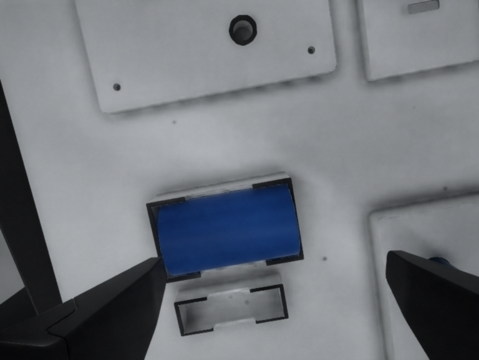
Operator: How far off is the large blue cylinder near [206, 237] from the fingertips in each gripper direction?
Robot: 1.0 in left, then 0.0 in up, then 1.0 in forward.
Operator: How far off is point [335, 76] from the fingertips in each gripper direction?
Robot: 1.3 in right, then 2.6 in up, then 2.6 in forward.
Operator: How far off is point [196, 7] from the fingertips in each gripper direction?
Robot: 1.3 in left, then 3.7 in up, then 2.3 in forward.
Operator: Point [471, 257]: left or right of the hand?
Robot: Right.
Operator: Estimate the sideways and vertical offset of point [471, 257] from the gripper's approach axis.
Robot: 3.9 in right, then 0.7 in down.
